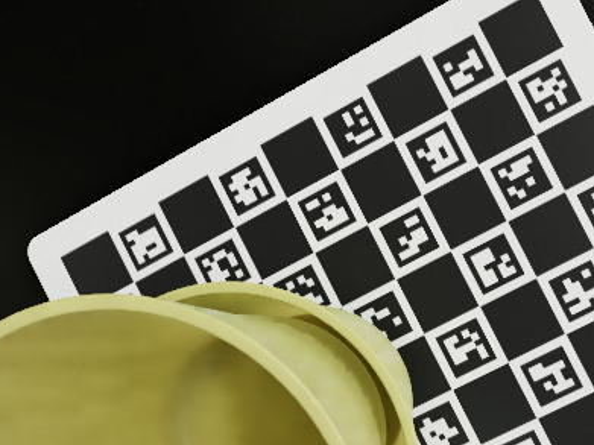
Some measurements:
What distance separates point (245, 242) from the camera?
[A] 0.228 m
[B] 0.112 m
A

Any idea how far point (230, 178) is from point (67, 135)?
[A] 0.128 m
[B] 0.064 m
B

How much distance lies between point (204, 383) and point (461, 208), point to point?
[A] 0.094 m
[B] 0.295 m
[C] 0.167 m
A

I need the actual distance from point (518, 293) to point (34, 398), not the on-screen one.
[A] 0.139 m
[B] 0.289 m
[C] 0.066 m
[D] 0.032 m
A

Which is further off, point (518, 293) or point (67, 135)?
[A] point (518, 293)
[B] point (67, 135)
B

Compare the depth of point (34, 398) and point (230, 178); which is closer to the camera?
[A] point (34, 398)
[B] point (230, 178)
A

Depth check: which is nearer the camera, point (461, 208) or point (204, 383)?
[A] point (461, 208)
[B] point (204, 383)
B

